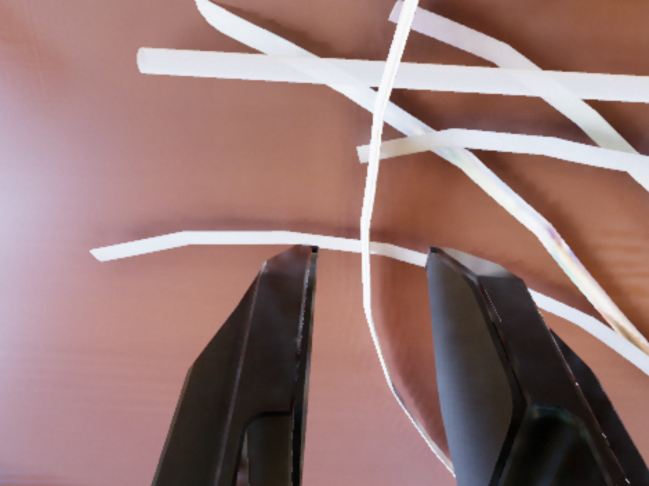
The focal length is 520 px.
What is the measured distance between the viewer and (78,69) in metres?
0.12

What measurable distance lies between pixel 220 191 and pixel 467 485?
0.09 metres

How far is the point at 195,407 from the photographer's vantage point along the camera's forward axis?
6.5 centimetres

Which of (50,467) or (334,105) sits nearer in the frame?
(334,105)

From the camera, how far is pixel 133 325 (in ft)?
0.51

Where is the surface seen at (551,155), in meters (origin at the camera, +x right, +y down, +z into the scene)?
(0.054, -0.021, 0.123)

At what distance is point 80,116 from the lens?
0.13m

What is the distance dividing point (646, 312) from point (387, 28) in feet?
0.36

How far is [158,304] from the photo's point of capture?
0.15 meters

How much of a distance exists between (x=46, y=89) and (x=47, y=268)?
51mm

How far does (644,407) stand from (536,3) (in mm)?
131

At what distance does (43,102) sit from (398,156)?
8.7 centimetres

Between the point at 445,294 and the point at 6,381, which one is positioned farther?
the point at 6,381

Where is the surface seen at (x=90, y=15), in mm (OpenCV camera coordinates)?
(-52, -51, 116)

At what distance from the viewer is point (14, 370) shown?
0.544 feet

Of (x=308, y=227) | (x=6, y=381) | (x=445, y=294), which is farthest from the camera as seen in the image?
(x=6, y=381)

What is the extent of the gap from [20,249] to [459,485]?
0.424 feet

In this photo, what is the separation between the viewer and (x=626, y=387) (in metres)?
0.16

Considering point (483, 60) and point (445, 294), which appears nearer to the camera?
point (445, 294)

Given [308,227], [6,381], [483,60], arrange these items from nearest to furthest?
[483,60]
[308,227]
[6,381]

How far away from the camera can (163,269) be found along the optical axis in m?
0.15

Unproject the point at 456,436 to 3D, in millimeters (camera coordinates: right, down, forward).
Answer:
(21, 31, 81)

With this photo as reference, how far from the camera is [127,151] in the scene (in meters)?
0.13
